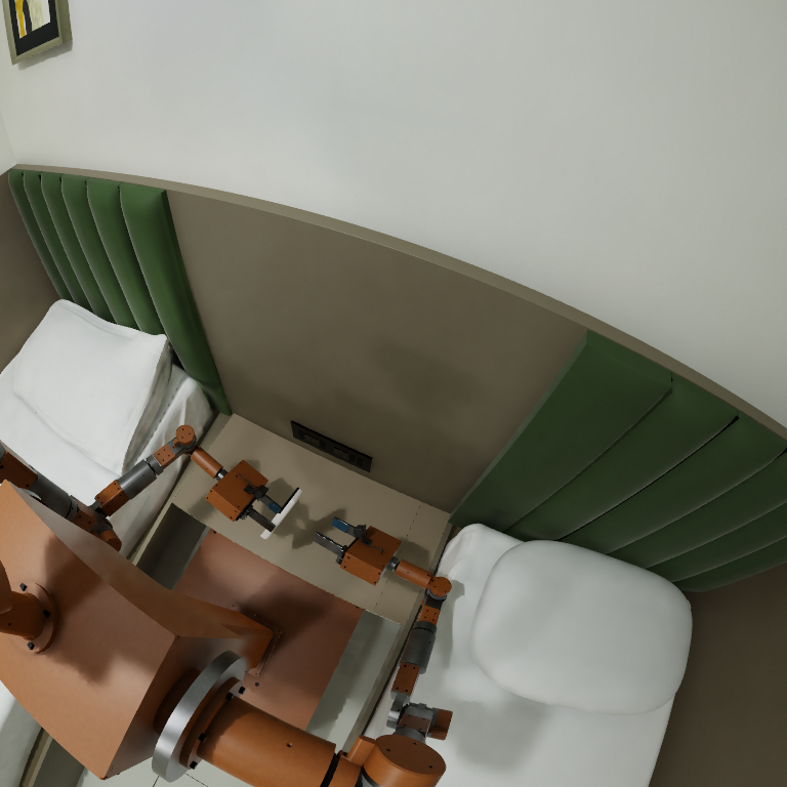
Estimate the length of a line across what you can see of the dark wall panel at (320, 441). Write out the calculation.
Physical size ≈ 26.6 cm
Endpoints: (292, 428), (371, 465)
Apparent size = √((371 - 292)² + (465 - 428)²) = 87 px
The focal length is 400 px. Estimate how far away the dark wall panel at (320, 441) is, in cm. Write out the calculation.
Distance = focal length × physical size / apparent size = 400 × 26.6 / 87 = 122.3 cm
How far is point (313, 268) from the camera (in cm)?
66.5
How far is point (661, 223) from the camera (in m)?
0.396
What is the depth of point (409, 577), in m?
0.823
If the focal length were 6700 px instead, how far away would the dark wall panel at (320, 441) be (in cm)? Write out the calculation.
Distance = focal length × physical size / apparent size = 6700 × 26.6 / 87 = 2048.5 cm
